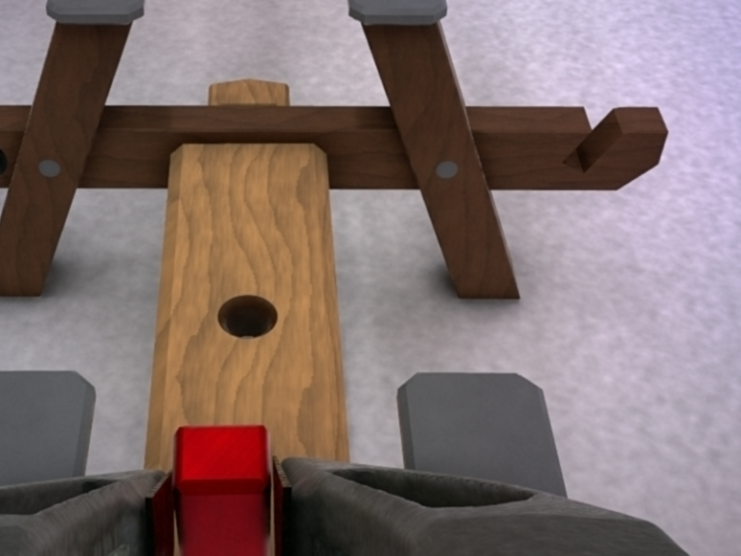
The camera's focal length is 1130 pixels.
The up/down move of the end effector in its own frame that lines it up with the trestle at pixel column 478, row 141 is 0.039 m up.
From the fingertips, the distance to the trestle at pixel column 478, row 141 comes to 0.141 m.
